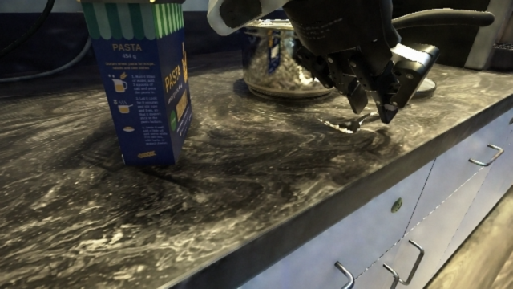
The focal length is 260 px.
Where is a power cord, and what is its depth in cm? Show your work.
Pixel: (8, 50)
Endpoints: (4, 56), (53, 4)
Span in the image = √((53 - 4)² + (56 - 4)²) = 71 px
Physical span ≈ 10.9 cm
Distance from the camera = focal length · physical span / span in the image = 260 · 10.9 / 71 = 39.9 cm
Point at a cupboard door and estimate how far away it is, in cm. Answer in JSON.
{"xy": [432, 240], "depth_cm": 62.0}
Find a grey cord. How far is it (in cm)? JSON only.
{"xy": [63, 68], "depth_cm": 48.7}
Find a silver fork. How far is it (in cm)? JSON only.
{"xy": [348, 128], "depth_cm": 29.7}
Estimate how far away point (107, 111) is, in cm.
33.7
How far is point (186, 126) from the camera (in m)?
0.28
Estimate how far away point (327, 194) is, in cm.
19.7
